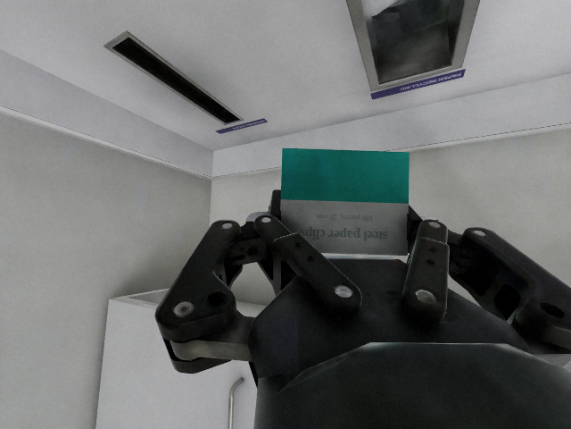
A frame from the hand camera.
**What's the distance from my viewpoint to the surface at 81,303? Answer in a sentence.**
From the viewpoint of this photo, the surface at 81,303 is 55.0 centimetres away.

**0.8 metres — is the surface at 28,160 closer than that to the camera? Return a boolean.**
true

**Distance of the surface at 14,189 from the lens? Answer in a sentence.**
Relative to the camera, the surface at 14,189 sits at a depth of 46.4 centimetres.

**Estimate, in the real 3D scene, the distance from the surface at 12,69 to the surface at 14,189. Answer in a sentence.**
The Euclidean distance from the surface at 12,69 to the surface at 14,189 measures 22.0 centimetres.

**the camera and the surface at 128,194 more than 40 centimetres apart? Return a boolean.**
true

